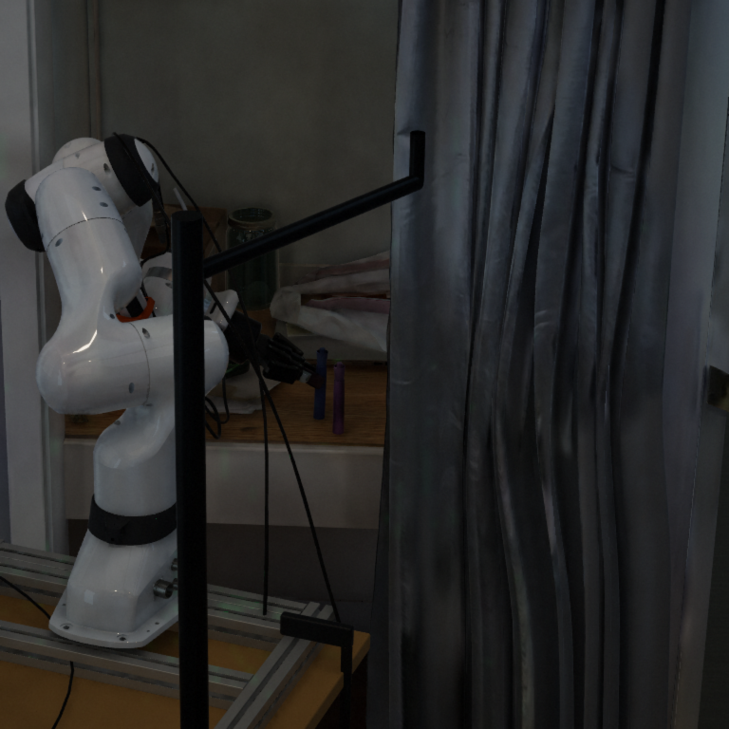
Of the spot at [122, 465] and the spot at [555, 645], the lower depth value goes to the spot at [122, 465].
Looking through the camera, the purple marker at pixel [337, 409] is about 3.65 metres away.
The estimated distance from the spot at [457, 270] to the purple marker at pixel [337, 409] is 0.48 metres.
Measured from the camera, the spot at [396, 268] is 3.27 metres away.
